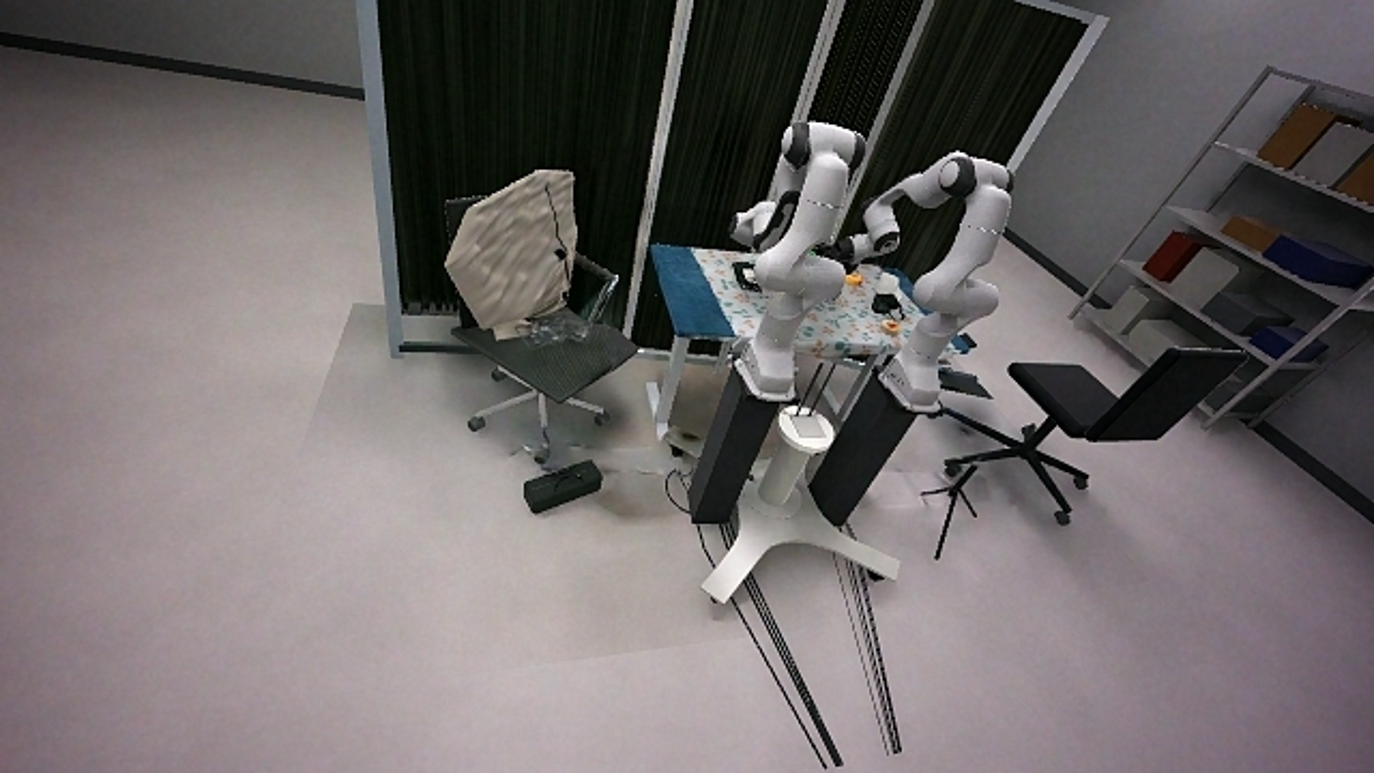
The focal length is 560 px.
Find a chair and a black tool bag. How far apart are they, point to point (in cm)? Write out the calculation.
Chair: at (1194, 368), depth ≈ 206.4 cm
Black tool bag: at (557, 488), depth ≈ 201.0 cm
Gap in the image plane ≈ 239.7 cm
Depth gap = 206.4 − 201.0 = 5.4 cm
Distance = √(gap in the image plane² + depth gap²) = √(239.7² + 5.4²) = 239.8 cm
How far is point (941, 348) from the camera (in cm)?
170.0
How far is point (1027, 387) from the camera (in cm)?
252.9
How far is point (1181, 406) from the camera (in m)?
2.241
